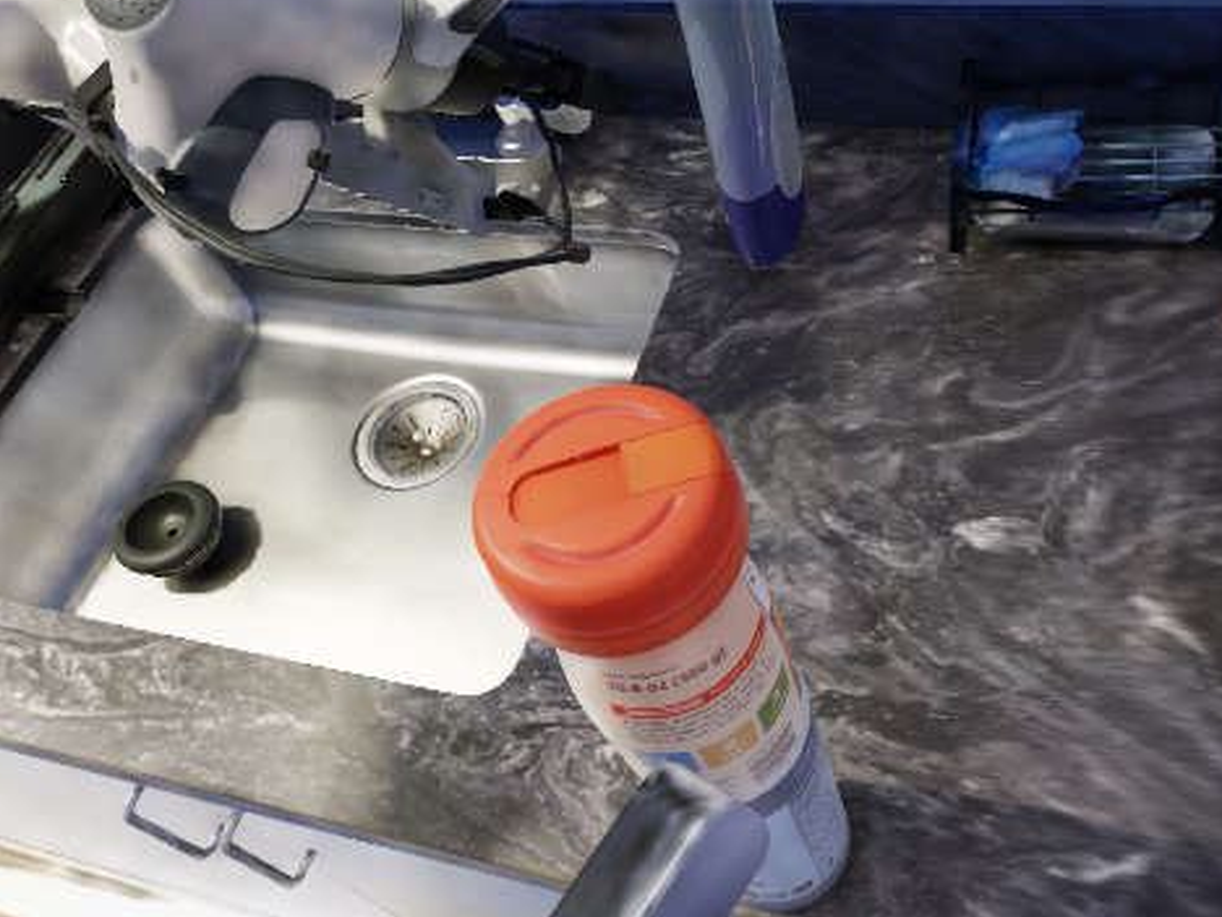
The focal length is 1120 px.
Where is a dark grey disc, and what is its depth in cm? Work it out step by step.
Position in the image: (176, 510)
Edges: (115, 529), (221, 529)
Apparent size = 221 - 115 = 106 px
Real size ≈ 8.8 cm
Depth = focal length · real size / apparent size = 1120 · 8.8 / 106 = 93.0 cm
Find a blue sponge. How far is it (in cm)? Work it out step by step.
Position in the image: (1048, 147)
Edges: (974, 146), (1080, 155)
Apparent size = √((1080 - 974)² + (155 - 146)²) = 106 px
Real size ≈ 6.8 cm
Depth = focal length · real size / apparent size = 1120 · 6.8 / 106 = 71.8 cm
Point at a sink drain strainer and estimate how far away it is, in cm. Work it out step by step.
Position in the image: (424, 442)
Edges: (373, 459), (464, 413)
Apparent size = √((464 - 373)² + (459 - 413)²) = 102 px
Real size ≈ 9.0 cm
Depth = focal length · real size / apparent size = 1120 · 9.0 / 102 = 98.8 cm
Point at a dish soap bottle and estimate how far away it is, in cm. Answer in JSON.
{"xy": [758, 100], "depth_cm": 70.8}
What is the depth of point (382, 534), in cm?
94.0
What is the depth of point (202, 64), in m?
0.536
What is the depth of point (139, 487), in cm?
100.9
